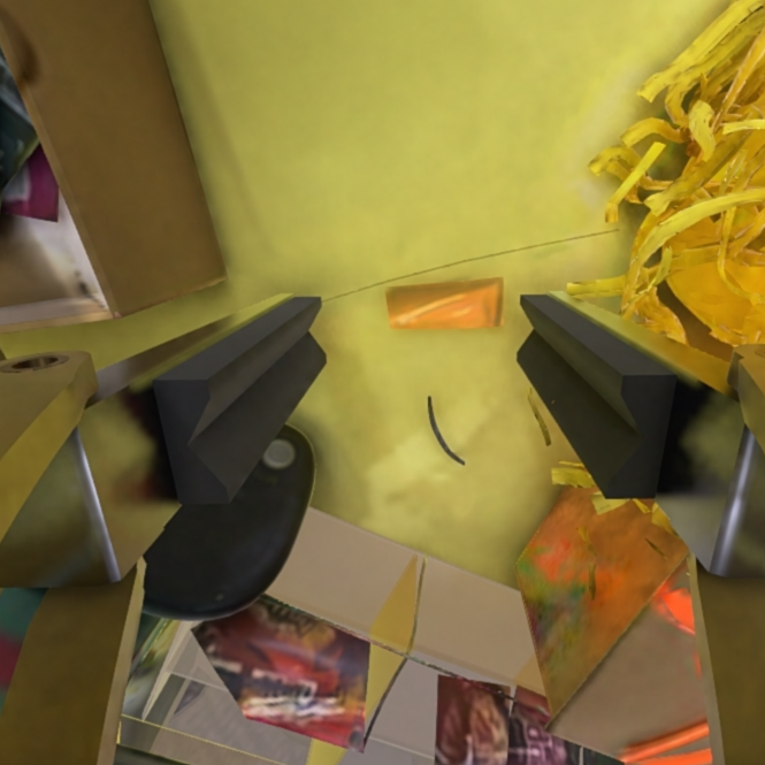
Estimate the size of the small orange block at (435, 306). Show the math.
True span ≈ 3.9 cm
Opposite edges: (387, 311), (503, 301)
Apparent span = √((503 - 387)² + (311 - 301)²) = 116 px
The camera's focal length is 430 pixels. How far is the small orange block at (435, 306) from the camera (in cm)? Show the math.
Depth = focal length · true span / apparent span = 430 · 3.9 / 116 = 14.5 cm
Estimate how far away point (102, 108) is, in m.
0.099
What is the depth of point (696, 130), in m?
0.097
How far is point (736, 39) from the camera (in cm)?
10.9
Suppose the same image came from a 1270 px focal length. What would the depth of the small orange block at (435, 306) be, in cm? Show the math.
Depth = focal length · true span / apparent span = 1270 · 3.9 / 116 = 42.7 cm
